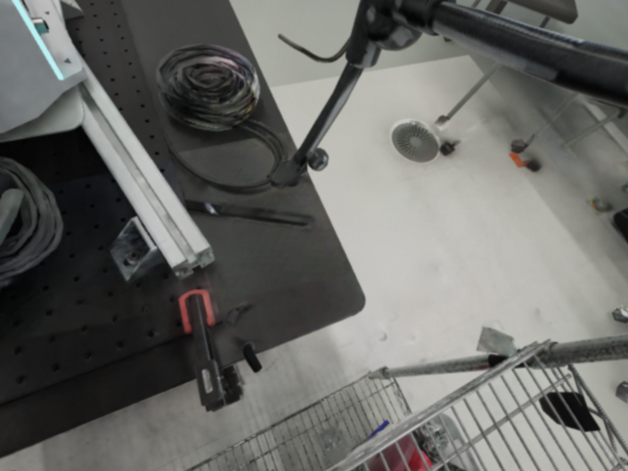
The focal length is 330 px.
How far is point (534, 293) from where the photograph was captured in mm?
1306

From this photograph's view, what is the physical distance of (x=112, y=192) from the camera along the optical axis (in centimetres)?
36.8

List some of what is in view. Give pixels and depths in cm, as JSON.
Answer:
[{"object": "long dark strip", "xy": [273, 217], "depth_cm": 39.7}]

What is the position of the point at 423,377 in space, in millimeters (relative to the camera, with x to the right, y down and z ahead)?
(363, 470, 1094)

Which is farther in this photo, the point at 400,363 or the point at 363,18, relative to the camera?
the point at 400,363

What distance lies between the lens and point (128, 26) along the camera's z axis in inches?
18.73

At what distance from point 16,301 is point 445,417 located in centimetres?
86.8

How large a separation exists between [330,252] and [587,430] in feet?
1.29

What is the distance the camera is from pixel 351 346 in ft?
3.59

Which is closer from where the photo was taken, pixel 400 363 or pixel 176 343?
pixel 176 343

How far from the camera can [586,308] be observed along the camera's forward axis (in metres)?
1.32

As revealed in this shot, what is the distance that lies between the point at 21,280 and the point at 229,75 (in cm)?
31.1

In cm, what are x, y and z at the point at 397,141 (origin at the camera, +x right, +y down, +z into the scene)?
(38.3, -43.0, 150.9)

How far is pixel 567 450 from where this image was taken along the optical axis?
1080 millimetres

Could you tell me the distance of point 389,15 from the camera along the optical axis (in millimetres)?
232

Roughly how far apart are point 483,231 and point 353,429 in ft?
3.04

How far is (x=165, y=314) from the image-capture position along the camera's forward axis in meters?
0.33

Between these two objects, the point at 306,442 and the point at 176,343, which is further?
the point at 306,442
